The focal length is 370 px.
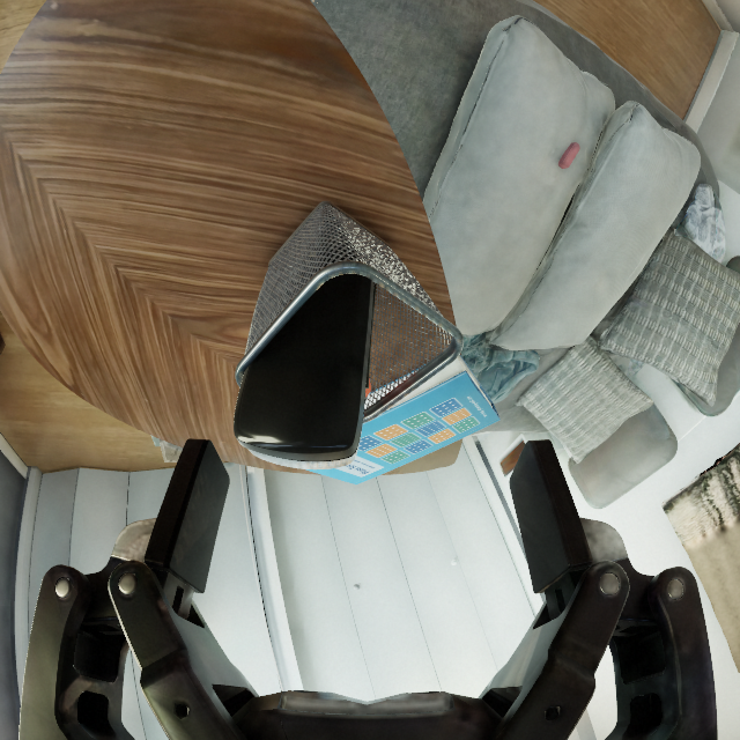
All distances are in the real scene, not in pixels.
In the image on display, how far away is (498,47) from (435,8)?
142 millimetres

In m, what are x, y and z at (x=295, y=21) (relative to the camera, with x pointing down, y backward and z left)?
(-0.186, -0.132, 0.040)

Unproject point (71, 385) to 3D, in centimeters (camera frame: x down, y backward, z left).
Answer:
(1.6, -30.0, 31.4)

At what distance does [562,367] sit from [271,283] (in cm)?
145.9

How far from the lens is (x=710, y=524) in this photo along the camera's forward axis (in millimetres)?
1087

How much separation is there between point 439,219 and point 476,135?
18.0 cm

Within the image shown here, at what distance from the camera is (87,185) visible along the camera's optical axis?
169 mm

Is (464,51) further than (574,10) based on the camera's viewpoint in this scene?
No

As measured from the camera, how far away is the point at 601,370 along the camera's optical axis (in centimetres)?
126.4

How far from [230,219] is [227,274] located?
0.155 feet

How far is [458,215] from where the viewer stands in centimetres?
62.8

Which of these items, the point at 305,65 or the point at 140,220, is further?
the point at 140,220

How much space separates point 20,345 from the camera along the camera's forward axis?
1.17 meters

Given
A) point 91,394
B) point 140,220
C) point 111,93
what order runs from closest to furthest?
point 111,93 → point 140,220 → point 91,394

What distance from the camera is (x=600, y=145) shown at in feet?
1.76

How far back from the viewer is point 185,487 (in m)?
0.08

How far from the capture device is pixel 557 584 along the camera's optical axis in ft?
0.23
